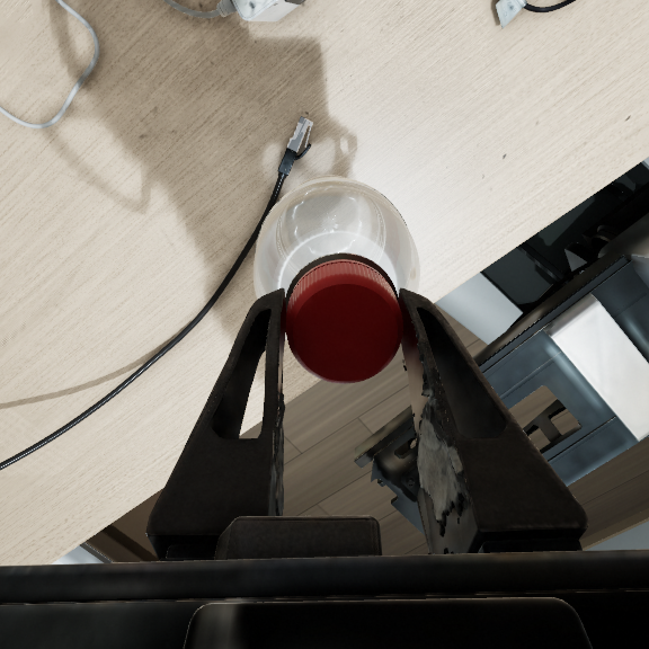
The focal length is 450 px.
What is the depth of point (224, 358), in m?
0.381
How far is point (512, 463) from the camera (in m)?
0.071
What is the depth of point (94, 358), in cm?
37.6
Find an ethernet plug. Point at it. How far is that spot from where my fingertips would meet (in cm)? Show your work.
Where the fingertips would meet: at (342, 305), depth: about 12.1 cm
Ethernet plug: at (289, 154), depth: about 30.5 cm
Forward = object depth - fingertip depth = 30.5 - 12.1 = 18.4 cm
Right of the fingertips: about -2.9 cm
Down from the fingertips: about -11.1 cm
Straight-line distance = sqrt(forward^2 + right^2 + down^2) = sqrt(18.4^2 + (-2.9)^2 + (-11.1)^2) = 21.7 cm
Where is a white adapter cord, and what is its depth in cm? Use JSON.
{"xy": [78, 16], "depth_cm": 27.6}
